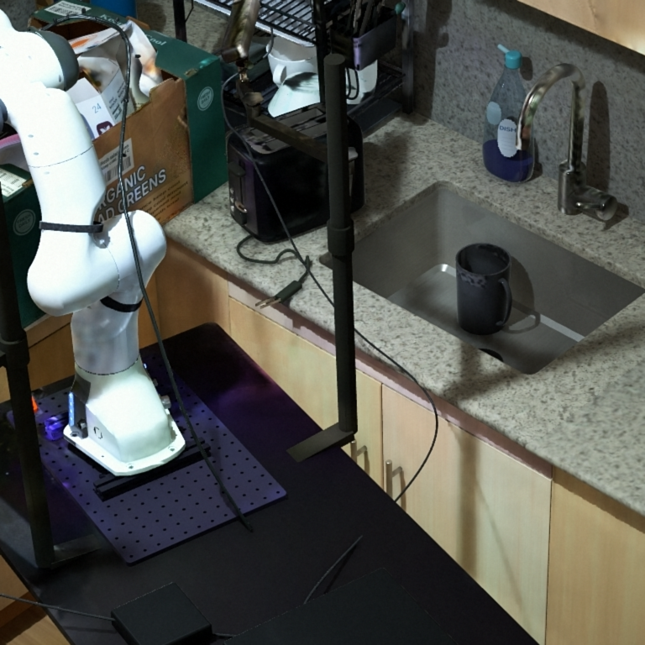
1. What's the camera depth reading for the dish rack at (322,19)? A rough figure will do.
Approximately 4.5 metres
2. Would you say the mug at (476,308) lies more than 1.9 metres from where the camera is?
Yes
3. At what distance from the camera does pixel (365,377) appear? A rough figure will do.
Approximately 4.4 metres
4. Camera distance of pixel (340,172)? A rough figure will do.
Approximately 3.8 metres
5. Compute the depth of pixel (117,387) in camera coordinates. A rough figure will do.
Approximately 4.0 metres
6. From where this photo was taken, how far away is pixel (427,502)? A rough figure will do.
Approximately 4.5 metres
